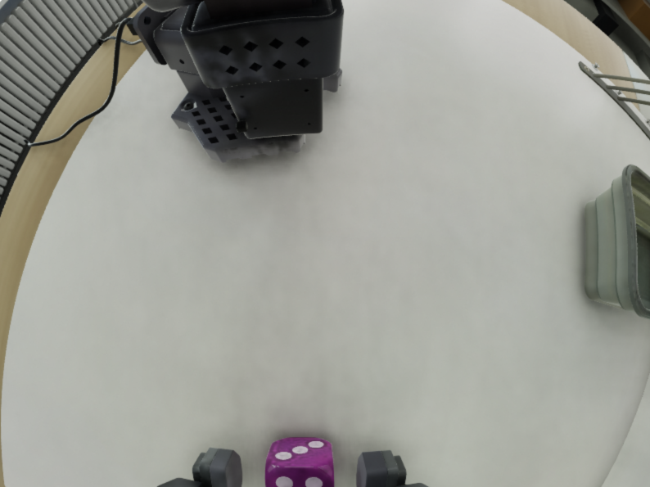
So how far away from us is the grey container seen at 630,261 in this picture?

11.8 cm.

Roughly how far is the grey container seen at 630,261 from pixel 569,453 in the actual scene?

16.9 cm.

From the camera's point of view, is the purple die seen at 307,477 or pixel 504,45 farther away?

Pixel 504,45.

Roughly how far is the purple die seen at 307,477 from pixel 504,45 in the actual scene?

38.3 cm.

